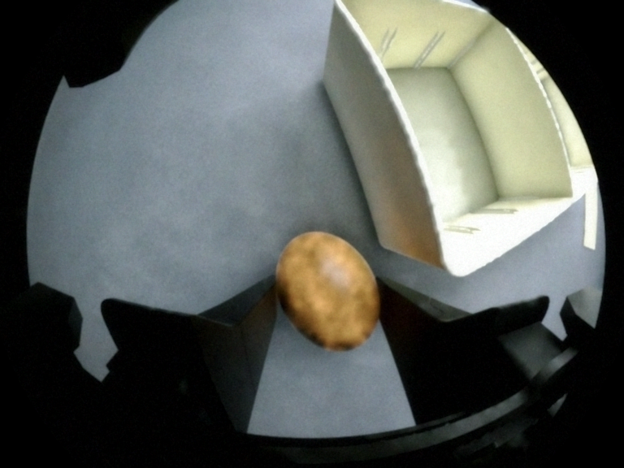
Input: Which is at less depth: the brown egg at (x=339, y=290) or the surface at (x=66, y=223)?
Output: brown egg at (x=339, y=290)
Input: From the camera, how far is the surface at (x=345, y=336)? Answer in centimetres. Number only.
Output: 8.2
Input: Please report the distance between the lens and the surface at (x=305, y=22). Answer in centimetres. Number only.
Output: 11.7
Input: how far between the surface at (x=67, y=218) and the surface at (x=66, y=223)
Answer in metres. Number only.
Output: 0.006
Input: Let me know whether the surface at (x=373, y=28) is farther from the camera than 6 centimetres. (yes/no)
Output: Yes.
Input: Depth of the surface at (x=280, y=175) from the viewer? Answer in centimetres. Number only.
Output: 12.5
